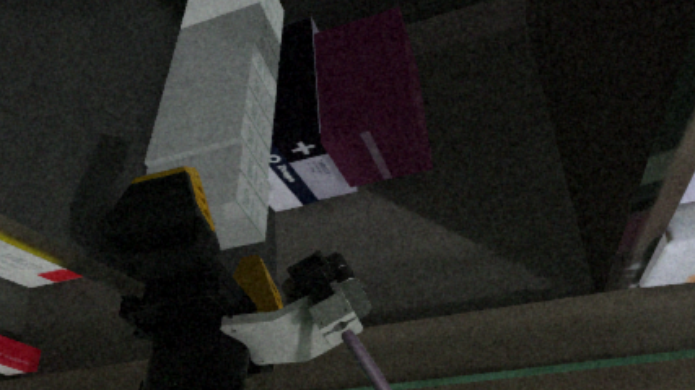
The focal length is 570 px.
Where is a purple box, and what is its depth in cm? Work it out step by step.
Position in the image: (376, 127)
Edge pixels: (355, 21), (382, 180)
Apparent size = sqrt((382 - 355)^2 + (180 - 21)^2) = 161 px
True size: about 15.7 cm
Distance from the camera = focal length * true size / apparent size = 570 * 15.7 / 161 = 55.6 cm
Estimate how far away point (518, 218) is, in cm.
55.8
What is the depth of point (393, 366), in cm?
51.0
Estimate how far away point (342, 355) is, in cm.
53.0
